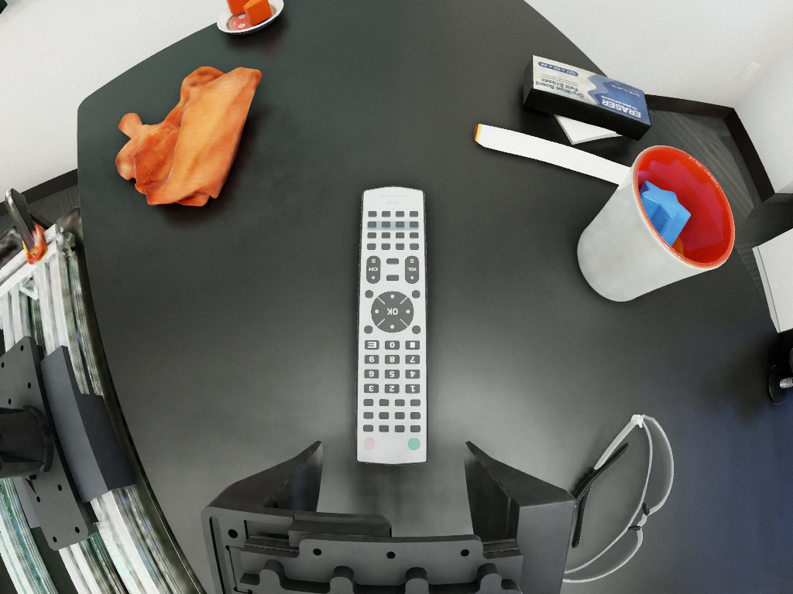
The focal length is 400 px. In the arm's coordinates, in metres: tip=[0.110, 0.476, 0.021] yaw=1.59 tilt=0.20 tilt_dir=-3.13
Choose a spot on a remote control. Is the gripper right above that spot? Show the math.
Remote control: at (389, 367)
Where the gripper would land: (394, 442)
Error right in the picture ~ -0.003 m
Error up in the picture ~ 0.050 m
Picture right, in the arm's axes = (cos(yaw), sin(yaw)) = (cos(1.59), sin(1.59)) = (-0.019, 1.000)
Picture up, in the arm's axes = (-sin(yaw), cos(yaw)) = (-1.000, -0.019)
Move = error right * picture right + error up * picture up = -0.003 * (-0.019, 1.000) + 0.050 * (-1.000, -0.019) = (-0.050, -0.004) m
Goal = tip + move = (0.110, 0.476) + (-0.050, -0.004) = (0.060, 0.472) m
Distance to move = sqrt((-0.050)**2 + (-0.004)**2) = 0.050 m
Lined up (within 0.02 m)? 0.050 >= 0.02, so no
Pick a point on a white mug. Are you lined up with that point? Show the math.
White mug: at (631, 244)
Where the gripper would land: (394, 442)
Error right in the picture ~ 0.151 m
Error up in the picture ~ 0.117 m
Picture right, in the arm's axes = (cos(yaw), sin(yaw)) = (cos(1.59), sin(1.59)) = (-0.019, 1.000)
Picture up, in the arm's axes = (-sin(yaw), cos(yaw)) = (-1.000, -0.019)
Move = error right * picture right + error up * picture up = 0.151 * (-0.019, 1.000) + 0.117 * (-1.000, -0.019) = (-0.120, 0.149) m
Goal = tip + move = (0.110, 0.476) + (-0.120, 0.149) = (-0.010, 0.625) m
Distance to move = sqrt((-0.120)**2 + 0.149**2) = 0.191 m
Lined up (within 0.02 m)? 0.191 >= 0.02, so no
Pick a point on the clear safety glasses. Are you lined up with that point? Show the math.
Clear safety glasses: at (616, 555)
Where the gripper would land: (394, 442)
Error right in the picture ~ 0.170 m
Error up in the picture ~ -0.105 m
Picture right, in the arm's axes = (cos(yaw), sin(yaw)) = (cos(1.59), sin(1.59)) = (-0.019, 1.000)
Picture up, in the arm's axes = (-sin(yaw), cos(yaw)) = (-1.000, -0.019)
Move = error right * picture right + error up * picture up = 0.170 * (-0.019, 1.000) + (-0.105) * (-1.000, -0.019) = (0.102, 0.172) m
Goal = tip + move = (0.110, 0.476) + (0.102, 0.172) = (0.212, 0.648) m
Distance to move = sqrt(0.102**2 + 0.172**2) = 0.200 m
Lined up (within 0.02 m)? 0.200 >= 0.02, so no
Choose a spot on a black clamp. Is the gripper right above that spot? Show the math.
Black clamp: at (778, 392)
Where the gripper would land: (394, 442)
Error right in the picture ~ 0.393 m
Error up in the picture ~ 0.000 m
Picture right, in the arm's axes = (cos(yaw), sin(yaw)) = (cos(1.59), sin(1.59)) = (-0.019, 1.000)
Picture up, in the arm's axes = (-sin(yaw), cos(yaw)) = (-1.000, -0.019)
Move = error right * picture right + error up * picture up = 0.393 * (-0.019, 1.000) + 0.000 * (-1.000, -0.019) = (-0.007, 0.393) m
Goal = tip + move = (0.110, 0.476) + (-0.007, 0.393) = (0.103, 0.869) m
Distance to move = sqrt((-0.007)**2 + 0.393**2) = 0.393 m
Lined up (within 0.02 m)? 0.393 >= 0.02, so no
